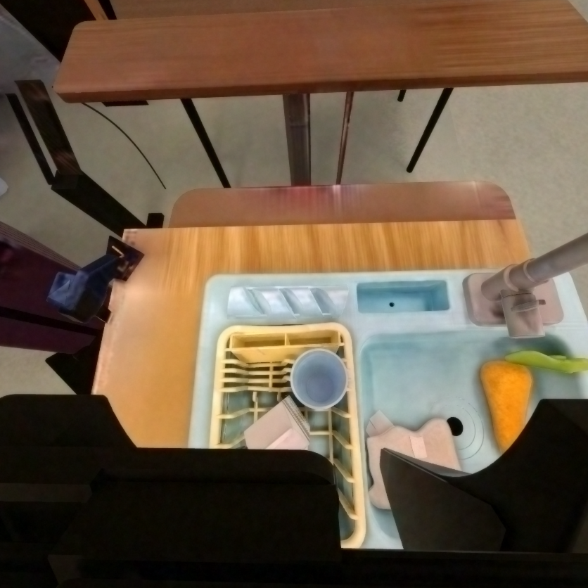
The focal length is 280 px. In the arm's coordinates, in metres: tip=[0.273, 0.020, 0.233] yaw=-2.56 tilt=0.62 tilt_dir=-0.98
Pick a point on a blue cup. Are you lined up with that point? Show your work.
Blue cup: pixel (328, 375)
Where the gripper would land if lowered vertically: (313, 409)
Offset right in the picture ≈ 0.015 m
Offset up in the picture ≈ 0.034 m
Picture right, in the arm's axes = (cos(yaw), sin(yaw)) = (cos(-2.56), sin(-2.56)) = (-0.836, -0.549)
Picture up, in the arm's axes = (-sin(yaw), cos(yaw)) = (0.549, -0.836)
Move = offset right * picture right + offset up * picture up = 0.015 * (-0.836, -0.549) + 0.034 * (0.549, -0.836) = (0.006, -0.037) m
New position = tip + move = (0.273, 0.020) + (0.006, -0.037) = (0.279, -0.017) m
Distance to move = sqrt(0.006^2 + (-0.037)^2) = 0.037 m
Lined up (within 0.02 m)? 0.037 >= 0.02, so no
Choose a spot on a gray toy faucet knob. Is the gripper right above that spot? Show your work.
Gray toy faucet knob: pixel (516, 309)
Where the gripper would land if lowered vertically: (313, 409)
Offset right in the picture ≈ 0.169 m
Offset up in the picture ≈ 0.090 m
Picture right, in the arm's axes = (cos(yaw), sin(yaw)) = (cos(-2.56), sin(-2.56)) = (-0.836, -0.549)
Picture up, in the arm's axes = (-sin(yaw), cos(yaw)) = (0.549, -0.836)
Move = offset right * picture right + offset up * picture up = 0.169 * (-0.836, -0.549) + 0.090 * (0.549, -0.836) = (-0.092, -0.168) m
New position = tip + move = (0.273, 0.020) + (-0.092, -0.168) = (0.181, -0.148) m
Distance to move = sqrt((-0.092)^2 + (-0.168)^2) = 0.192 m
Lined up (within 0.02 m)? 0.192 >= 0.02, so no
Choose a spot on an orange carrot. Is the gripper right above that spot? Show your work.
Orange carrot: pixel (506, 411)
Where the gripper would land if lowered vertically: (313, 409)
Offset right in the picture ≈ 0.193 m
Offset up in the picture ≈ 0.002 m
Picture right, in the arm's axes = (cos(yaw), sin(yaw)) = (cos(-2.56), sin(-2.56)) = (-0.836, -0.549)
Picture up, in the arm's axes = (-sin(yaw), cos(yaw)) = (0.549, -0.836)
Move = offset right * picture right + offset up * picture up = 0.193 * (-0.836, -0.549) + 0.002 * (0.549, -0.836) = (-0.160, -0.108) m
New position = tip + move = (0.273, 0.020) + (-0.160, -0.108) = (0.113, -0.088) m
Distance to move = sqrt((-0.160)^2 + (-0.108)^2) = 0.193 m
Lined up (within 0.02 m)? 0.193 >= 0.02, so no
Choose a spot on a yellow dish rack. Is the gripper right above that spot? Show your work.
Yellow dish rack: pixel (269, 344)
Where the gripper would land if lowered vertically: (313, 409)
Offset right in the picture ≈ -0.049 m
Offset up in the picture ≈ 0.068 m
Picture right, in the arm's axes = (cos(yaw), sin(yaw)) = (cos(-2.56), sin(-2.56)) = (-0.836, -0.549)
Picture up, in the arm's axes = (-sin(yaw), cos(yaw)) = (0.549, -0.836)
Move = offset right * picture right + offset up * picture up = -0.049 * (-0.836, -0.549) + 0.068 * (0.549, -0.836) = (0.078, -0.030) m
New position = tip + move = (0.273, 0.020) + (0.078, -0.030) = (0.351, -0.010) m
Distance to move = sqrt(0.078^2 + (-0.030)^2) = 0.084 m
Lined up (within 0.02 m)? 0.084 >= 0.02, so no
